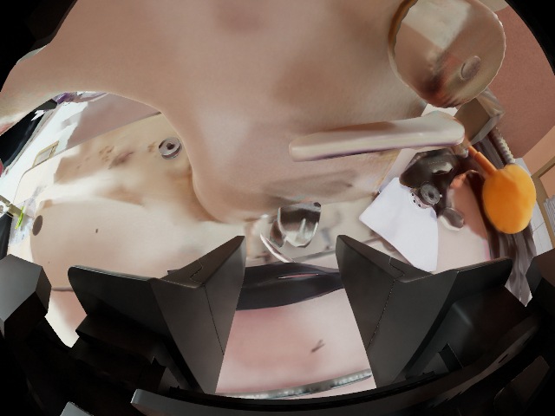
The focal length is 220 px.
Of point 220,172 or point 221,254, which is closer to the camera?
point 221,254

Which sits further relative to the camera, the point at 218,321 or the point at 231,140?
the point at 231,140

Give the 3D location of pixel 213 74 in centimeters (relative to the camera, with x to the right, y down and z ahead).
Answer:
(-2.1, -4.4, 6.2)

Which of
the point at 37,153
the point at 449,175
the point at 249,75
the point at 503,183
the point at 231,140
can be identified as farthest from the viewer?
the point at 37,153

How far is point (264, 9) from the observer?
0.144ft

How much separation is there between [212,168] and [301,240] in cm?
7.2

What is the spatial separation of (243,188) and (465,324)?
0.114m

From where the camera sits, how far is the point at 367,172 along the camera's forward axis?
0.433 feet

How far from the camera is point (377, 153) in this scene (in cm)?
11.4

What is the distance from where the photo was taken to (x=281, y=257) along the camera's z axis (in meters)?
0.134

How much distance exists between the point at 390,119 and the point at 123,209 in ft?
0.658

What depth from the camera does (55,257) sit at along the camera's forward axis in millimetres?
134

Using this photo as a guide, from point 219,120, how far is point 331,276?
0.105 metres

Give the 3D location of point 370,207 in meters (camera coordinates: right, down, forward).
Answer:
(0.070, 0.000, 0.156)

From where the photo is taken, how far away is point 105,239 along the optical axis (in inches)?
5.70

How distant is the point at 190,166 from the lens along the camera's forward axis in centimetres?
17.3

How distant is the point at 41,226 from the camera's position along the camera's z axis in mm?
146
